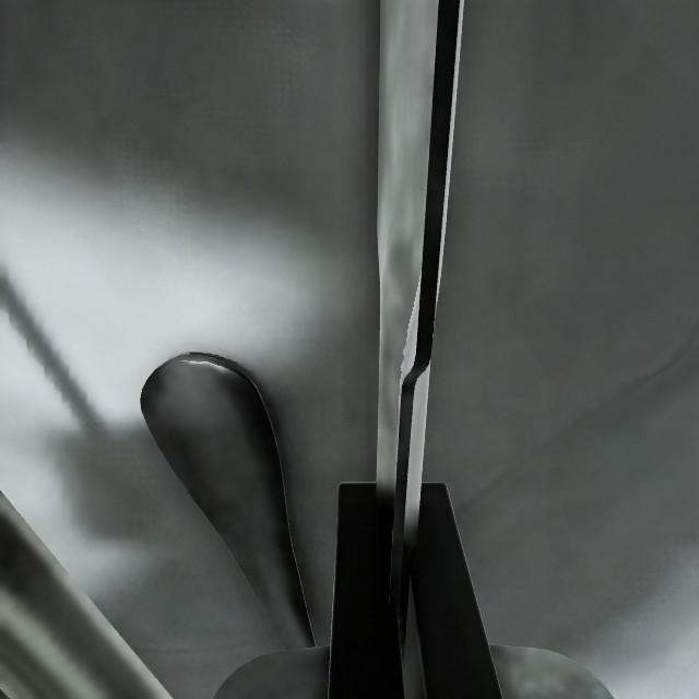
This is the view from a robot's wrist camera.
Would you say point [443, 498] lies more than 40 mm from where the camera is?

yes

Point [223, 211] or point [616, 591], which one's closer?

point [223, 211]

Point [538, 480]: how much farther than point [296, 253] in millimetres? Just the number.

22

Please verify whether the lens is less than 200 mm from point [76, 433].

yes

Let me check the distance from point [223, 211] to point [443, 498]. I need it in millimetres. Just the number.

52

